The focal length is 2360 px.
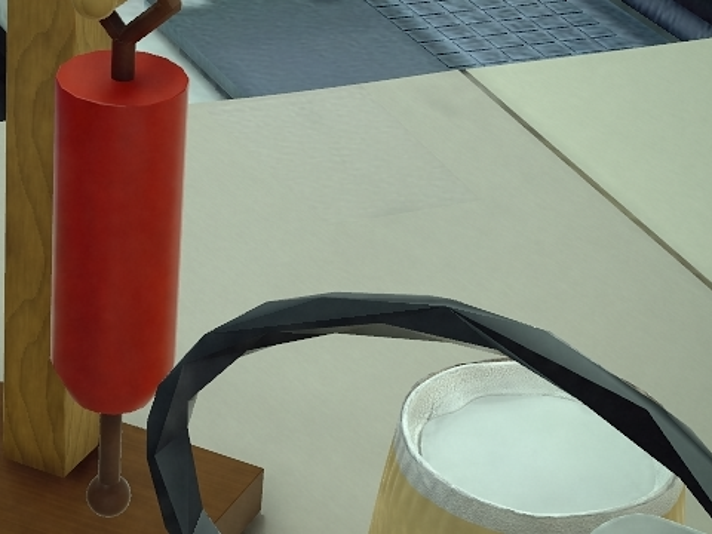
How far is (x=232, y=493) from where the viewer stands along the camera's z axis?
528 mm

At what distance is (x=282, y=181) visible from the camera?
2.254 feet

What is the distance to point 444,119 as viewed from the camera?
2.402 feet

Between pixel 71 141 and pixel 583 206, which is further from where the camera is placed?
pixel 583 206

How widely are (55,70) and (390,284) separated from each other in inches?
7.12

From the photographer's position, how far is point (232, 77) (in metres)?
1.15

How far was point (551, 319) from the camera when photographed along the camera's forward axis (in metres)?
0.63

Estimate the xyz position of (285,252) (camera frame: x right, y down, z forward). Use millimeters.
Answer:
(-19, -4, 651)

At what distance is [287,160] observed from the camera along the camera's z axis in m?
0.70

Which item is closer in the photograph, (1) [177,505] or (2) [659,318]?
(1) [177,505]

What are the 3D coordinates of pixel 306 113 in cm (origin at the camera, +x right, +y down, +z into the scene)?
(-1.5, -4.7, 72.8)

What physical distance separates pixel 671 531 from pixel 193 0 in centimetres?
99.3

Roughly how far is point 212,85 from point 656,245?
1.741 feet

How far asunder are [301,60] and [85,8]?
76.8cm

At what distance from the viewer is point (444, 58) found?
118.1cm

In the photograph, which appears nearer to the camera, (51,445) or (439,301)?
(439,301)

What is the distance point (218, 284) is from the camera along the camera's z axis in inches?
24.91
